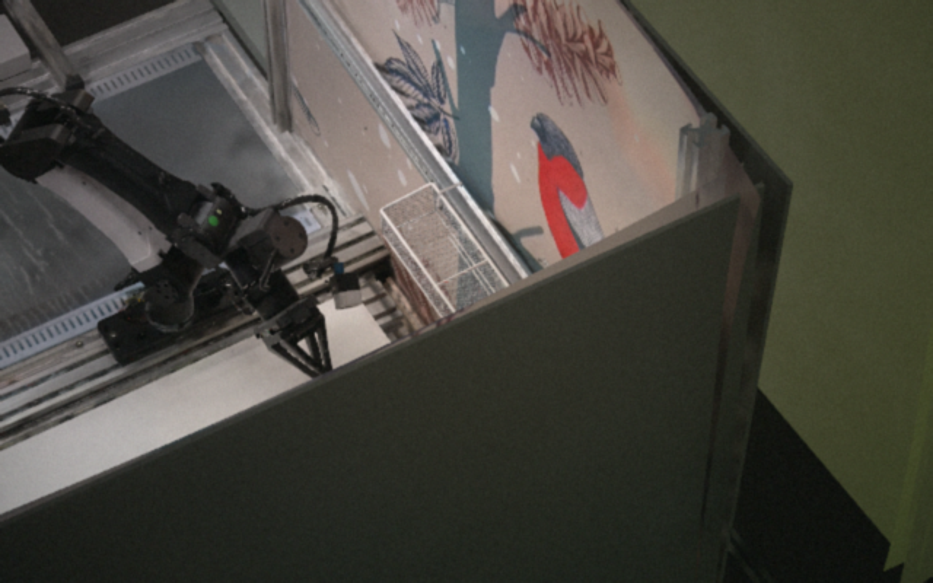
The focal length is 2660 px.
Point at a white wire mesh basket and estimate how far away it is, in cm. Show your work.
Location: (438, 290)
Edges: (409, 272), (469, 229)
Apparent size = sqrt((469 - 409)**2 + (272 - 229)**2) = 74 px
Real size ~ 9.7 cm
Distance from the camera = focal length * real size / apparent size = 2660 * 9.7 / 74 = 348.7 cm
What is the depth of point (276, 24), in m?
3.70
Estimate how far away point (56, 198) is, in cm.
379.6
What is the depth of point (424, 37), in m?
3.27
